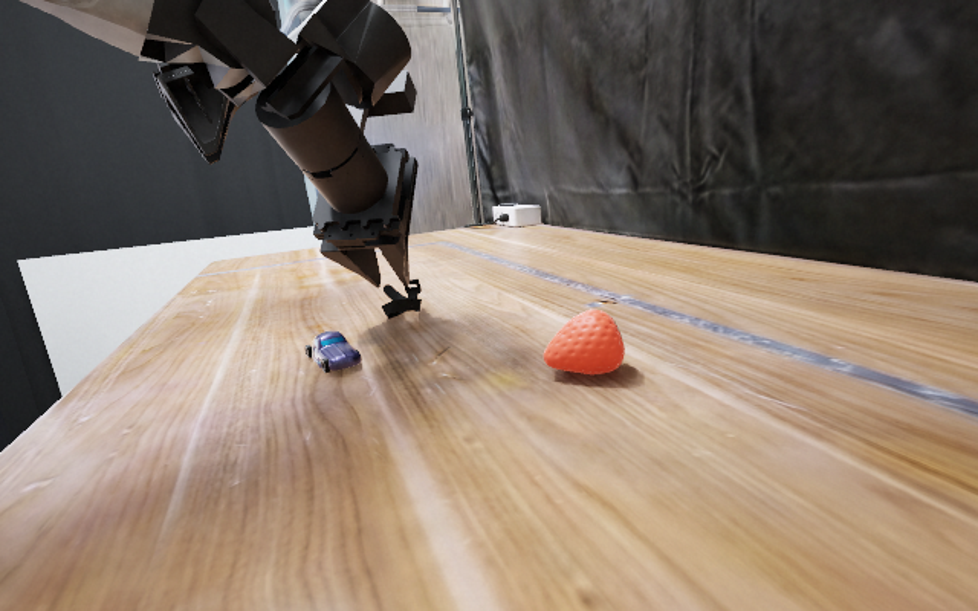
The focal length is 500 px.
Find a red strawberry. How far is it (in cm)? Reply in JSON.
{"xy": [587, 350], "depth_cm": 30.7}
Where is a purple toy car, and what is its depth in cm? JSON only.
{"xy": [327, 352], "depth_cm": 38.4}
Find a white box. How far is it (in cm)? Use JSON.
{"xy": [508, 213], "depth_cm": 119.5}
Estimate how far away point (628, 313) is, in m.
0.447
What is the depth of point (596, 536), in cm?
18.6
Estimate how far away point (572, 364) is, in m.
0.314
